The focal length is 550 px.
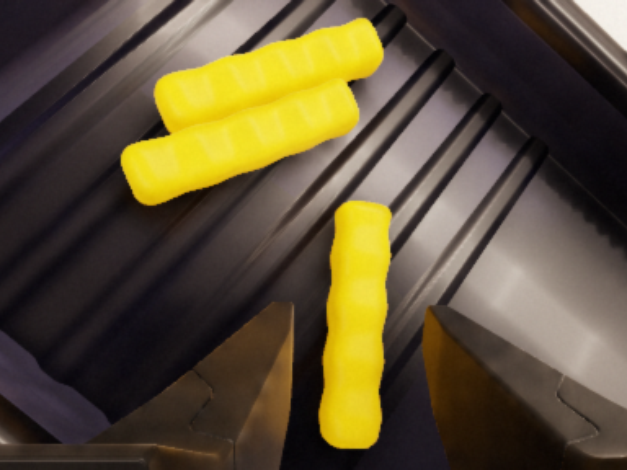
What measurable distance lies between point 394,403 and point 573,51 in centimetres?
9.1

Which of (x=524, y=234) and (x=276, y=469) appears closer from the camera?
(x=276, y=469)

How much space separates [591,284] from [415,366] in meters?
0.06

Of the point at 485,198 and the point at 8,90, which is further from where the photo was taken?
the point at 485,198

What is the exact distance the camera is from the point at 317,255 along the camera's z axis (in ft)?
0.42

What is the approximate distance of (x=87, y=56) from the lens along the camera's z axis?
0.413ft

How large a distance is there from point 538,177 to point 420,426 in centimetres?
7.3

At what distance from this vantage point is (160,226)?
0.400 feet

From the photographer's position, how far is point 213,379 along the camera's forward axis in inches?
2.89

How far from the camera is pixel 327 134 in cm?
12.5

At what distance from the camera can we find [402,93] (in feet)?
0.46

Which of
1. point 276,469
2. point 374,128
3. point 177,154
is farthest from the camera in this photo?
point 374,128

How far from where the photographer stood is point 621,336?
0.14 metres

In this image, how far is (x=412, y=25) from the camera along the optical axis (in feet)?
0.48

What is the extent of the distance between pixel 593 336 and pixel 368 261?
0.07 meters

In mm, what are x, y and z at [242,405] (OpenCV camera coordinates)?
(-8, 20, 67)

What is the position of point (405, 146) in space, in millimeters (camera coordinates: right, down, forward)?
(24, -23, 140)

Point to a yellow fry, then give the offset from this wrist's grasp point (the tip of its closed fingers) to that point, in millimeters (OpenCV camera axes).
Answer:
[345,423], offset (-3, 19, 0)
